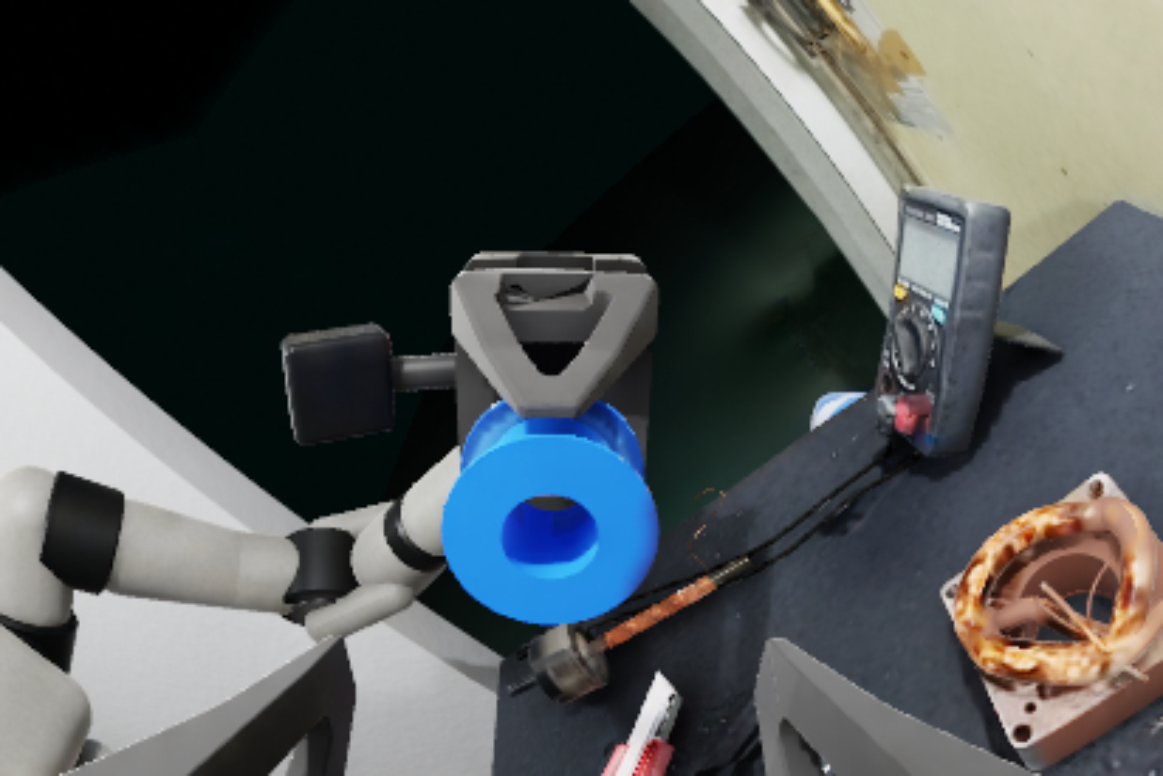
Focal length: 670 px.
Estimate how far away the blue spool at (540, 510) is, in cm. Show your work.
Real span ≈ 4.8 cm
Endpoints: (443, 510), (654, 510)
Span in the image = 654 − 443 = 211 px
Depth = focal length × real span ÷ span in the image = 670 × 4.8 ÷ 211 = 15.2 cm
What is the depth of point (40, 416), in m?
0.843
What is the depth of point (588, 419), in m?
0.175
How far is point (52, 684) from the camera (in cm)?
33.6
